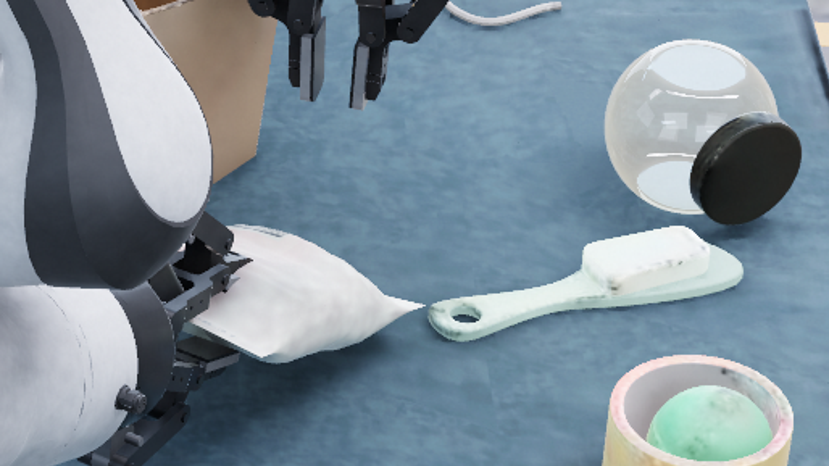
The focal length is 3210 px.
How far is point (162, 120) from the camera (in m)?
1.21
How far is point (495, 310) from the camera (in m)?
1.63
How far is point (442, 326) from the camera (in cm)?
162.0
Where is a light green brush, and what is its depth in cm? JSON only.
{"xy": [626, 281], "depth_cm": 164.6}
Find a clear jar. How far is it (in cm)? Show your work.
Location: (652, 165)
Endpoints: (628, 186), (735, 50)
Size in the image = √((735 − 628)² + (186 − 50)²) = 173 px
True size ≈ 9.3 cm
Distance = focal length × true size / size in the image = 3210 × 9.3 / 173 = 172.6 cm
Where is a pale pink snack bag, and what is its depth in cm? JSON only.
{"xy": [297, 274], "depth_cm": 152.3}
